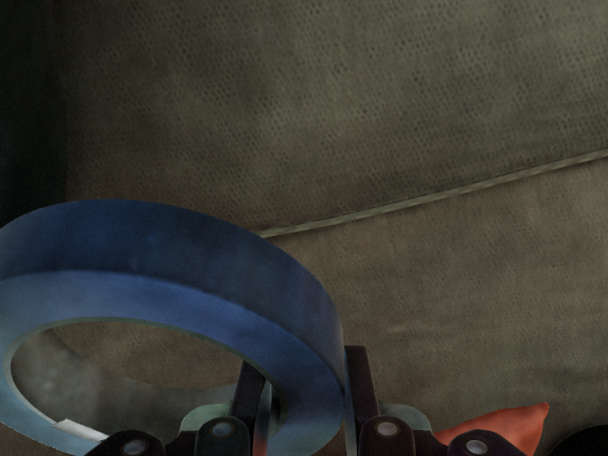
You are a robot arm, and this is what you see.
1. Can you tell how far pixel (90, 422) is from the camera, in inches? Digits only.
7.5
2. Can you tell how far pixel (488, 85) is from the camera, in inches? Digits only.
11.4
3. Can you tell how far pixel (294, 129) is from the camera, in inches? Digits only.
11.8
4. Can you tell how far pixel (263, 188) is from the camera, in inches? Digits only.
12.4
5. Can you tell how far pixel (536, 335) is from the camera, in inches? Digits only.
14.8
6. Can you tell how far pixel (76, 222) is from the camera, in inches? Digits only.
5.5
